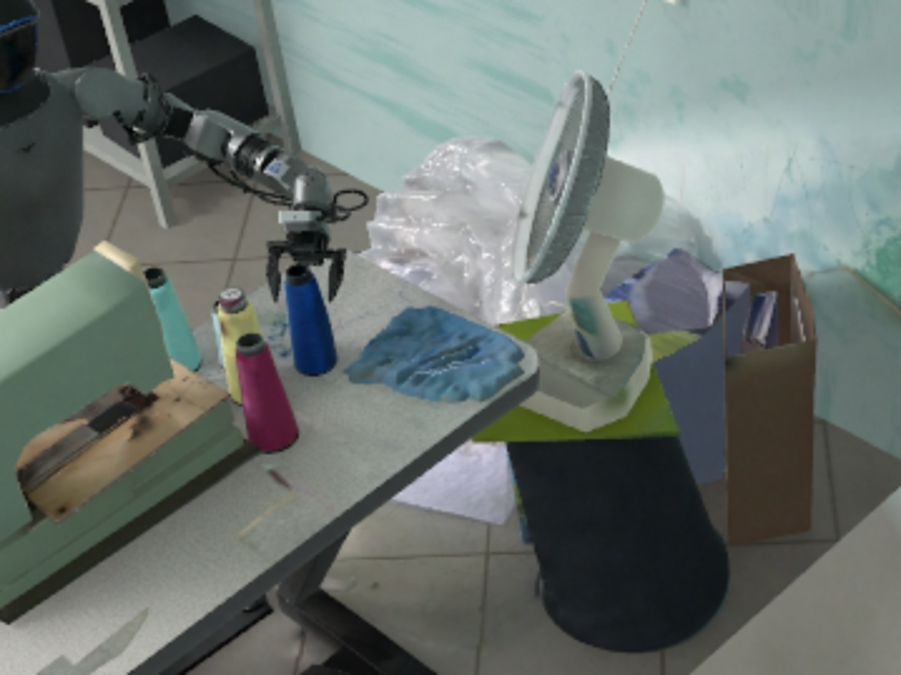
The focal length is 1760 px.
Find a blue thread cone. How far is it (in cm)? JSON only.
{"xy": [304, 312], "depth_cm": 245.1}
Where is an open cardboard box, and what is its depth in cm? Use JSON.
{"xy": [769, 392], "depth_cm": 292.1}
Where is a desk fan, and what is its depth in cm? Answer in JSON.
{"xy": [563, 184], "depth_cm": 252.1}
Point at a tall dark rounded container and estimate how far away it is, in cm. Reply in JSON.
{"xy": [618, 563], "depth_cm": 285.4}
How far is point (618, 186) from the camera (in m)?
2.526
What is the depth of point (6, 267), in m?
2.513
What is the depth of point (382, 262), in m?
3.447
